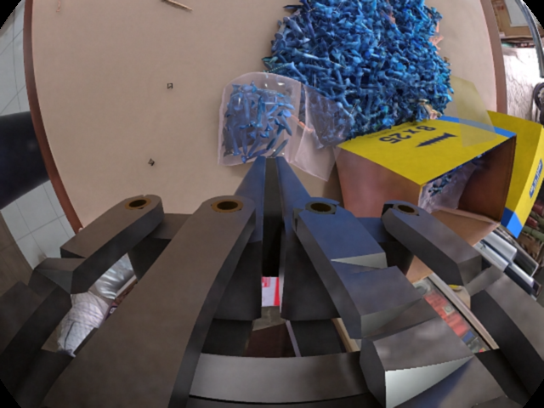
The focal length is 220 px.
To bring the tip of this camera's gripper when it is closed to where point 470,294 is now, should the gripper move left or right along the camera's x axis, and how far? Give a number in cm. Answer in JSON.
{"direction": "right", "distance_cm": 2.9}

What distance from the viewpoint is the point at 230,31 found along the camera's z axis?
0.454ft

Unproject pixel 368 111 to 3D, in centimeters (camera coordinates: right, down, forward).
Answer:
(8.5, -8.2, 17.3)

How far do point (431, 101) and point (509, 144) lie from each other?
96 mm

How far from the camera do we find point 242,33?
0.14m

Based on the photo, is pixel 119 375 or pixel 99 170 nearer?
pixel 119 375

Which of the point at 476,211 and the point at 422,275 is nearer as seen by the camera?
the point at 422,275

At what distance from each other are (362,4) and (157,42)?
17.7 centimetres

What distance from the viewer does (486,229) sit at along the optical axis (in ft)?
0.48

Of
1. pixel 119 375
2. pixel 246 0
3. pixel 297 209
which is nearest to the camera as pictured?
pixel 119 375

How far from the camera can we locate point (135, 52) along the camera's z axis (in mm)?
130

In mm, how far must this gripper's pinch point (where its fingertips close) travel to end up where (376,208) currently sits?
86

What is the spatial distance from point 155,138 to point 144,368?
18.9 centimetres

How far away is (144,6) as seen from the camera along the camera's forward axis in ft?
0.37

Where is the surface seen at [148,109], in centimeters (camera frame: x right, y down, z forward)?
(-10.2, -7.8, 15.3)

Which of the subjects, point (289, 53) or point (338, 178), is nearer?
point (289, 53)

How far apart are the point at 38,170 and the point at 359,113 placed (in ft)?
1.82

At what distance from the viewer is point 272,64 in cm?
14.8

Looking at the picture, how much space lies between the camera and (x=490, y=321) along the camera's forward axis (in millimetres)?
16

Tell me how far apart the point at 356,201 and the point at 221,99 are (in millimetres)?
139

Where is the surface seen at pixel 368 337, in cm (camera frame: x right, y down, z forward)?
(0.9, 1.3, 1.7)

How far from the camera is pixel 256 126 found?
14.6 centimetres

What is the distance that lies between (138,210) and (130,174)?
0.562 feet

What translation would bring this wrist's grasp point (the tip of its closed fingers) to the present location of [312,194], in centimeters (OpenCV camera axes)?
(3.9, 0.4, 9.6)

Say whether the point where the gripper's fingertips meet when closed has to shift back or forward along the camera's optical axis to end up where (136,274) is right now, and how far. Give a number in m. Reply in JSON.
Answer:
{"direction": "back", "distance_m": 0.069}

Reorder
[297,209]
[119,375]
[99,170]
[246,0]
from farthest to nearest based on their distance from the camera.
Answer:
[99,170]
[246,0]
[297,209]
[119,375]

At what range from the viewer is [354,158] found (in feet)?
0.51
